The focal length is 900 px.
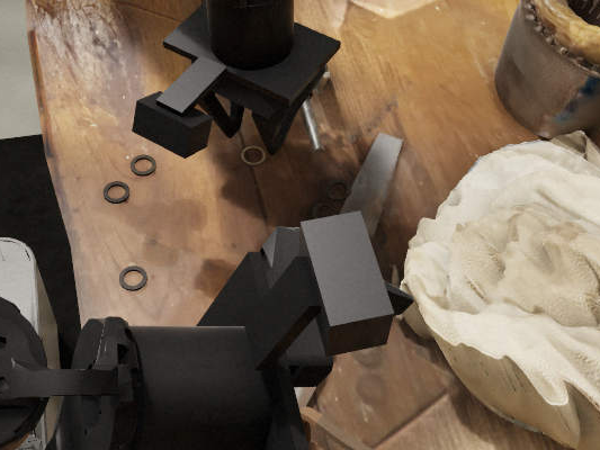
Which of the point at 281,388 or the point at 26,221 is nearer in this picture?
the point at 281,388

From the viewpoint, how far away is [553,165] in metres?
0.62

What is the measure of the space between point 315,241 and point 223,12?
11.39 inches

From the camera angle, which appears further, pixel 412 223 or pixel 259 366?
pixel 412 223

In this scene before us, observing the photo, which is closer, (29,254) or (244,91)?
(244,91)

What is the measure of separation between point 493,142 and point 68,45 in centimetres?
36.5

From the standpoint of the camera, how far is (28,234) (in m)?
1.55

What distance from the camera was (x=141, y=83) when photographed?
745 mm

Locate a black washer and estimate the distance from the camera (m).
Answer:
(145, 278), 0.635 m

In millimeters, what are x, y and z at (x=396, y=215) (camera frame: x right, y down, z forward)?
(73, -7, 684)

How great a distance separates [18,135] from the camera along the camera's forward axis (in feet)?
5.51

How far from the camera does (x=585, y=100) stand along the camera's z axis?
2.265 feet

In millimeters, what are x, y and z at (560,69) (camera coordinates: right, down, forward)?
(196, -117, 681)

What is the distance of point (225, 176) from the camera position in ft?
2.28

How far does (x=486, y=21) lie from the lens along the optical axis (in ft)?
2.67

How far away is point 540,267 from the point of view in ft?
1.91

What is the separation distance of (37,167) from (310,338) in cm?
135.8

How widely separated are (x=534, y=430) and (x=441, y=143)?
0.25 meters

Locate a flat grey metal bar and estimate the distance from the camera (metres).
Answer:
(377,170), 0.703 metres
